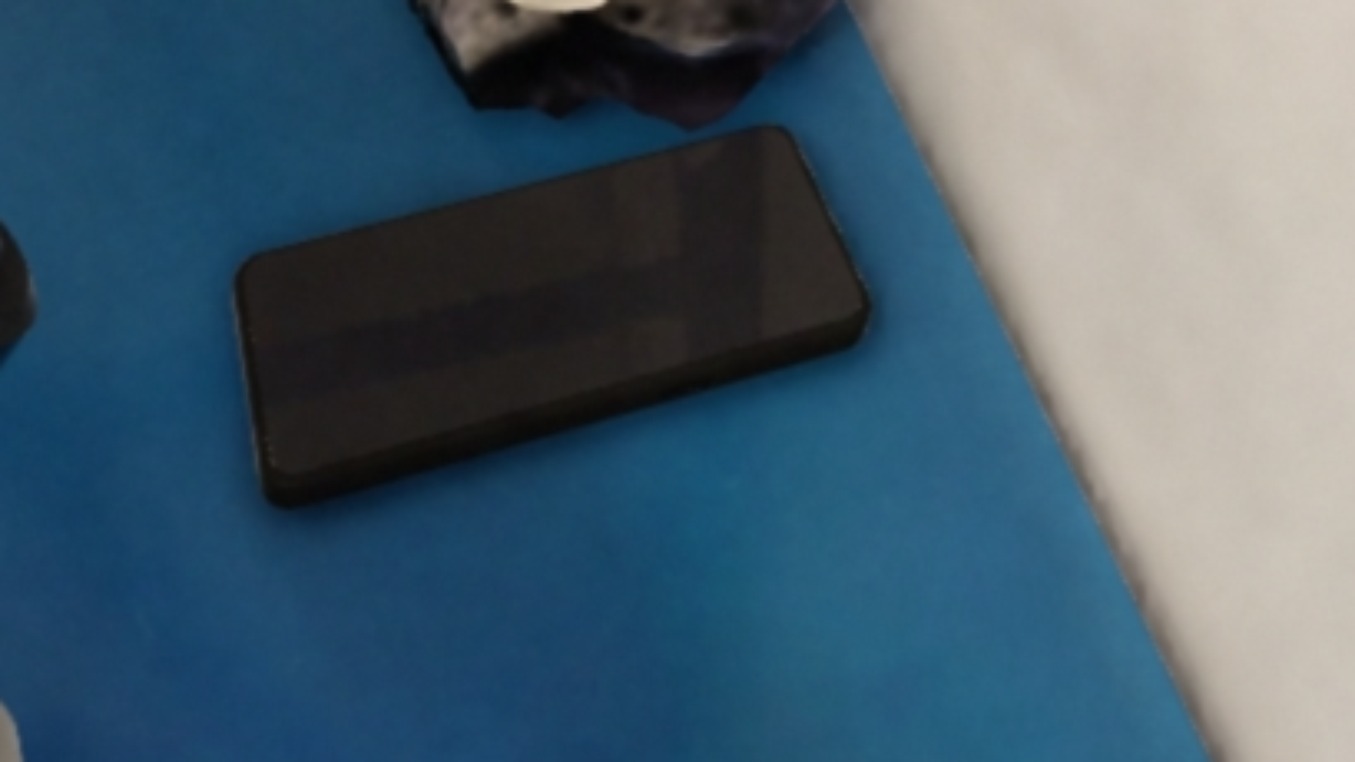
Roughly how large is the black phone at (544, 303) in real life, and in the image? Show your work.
True span ≈ 16.6 cm
Endpoints: (245, 389), (834, 221)
Apparent span = √((834 − 245)² + (389 − 221)²) = 612 px
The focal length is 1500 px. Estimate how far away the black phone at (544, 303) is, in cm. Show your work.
Depth = focal length × true span ÷ apparent span = 1500 × 16.6 ÷ 612 = 40.7 cm
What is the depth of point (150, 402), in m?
0.400
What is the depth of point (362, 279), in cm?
41.2
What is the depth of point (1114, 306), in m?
0.350
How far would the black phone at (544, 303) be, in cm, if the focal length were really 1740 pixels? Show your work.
Depth = focal length × true span ÷ apparent span = 1740 × 16.6 ÷ 612 = 47.2 cm
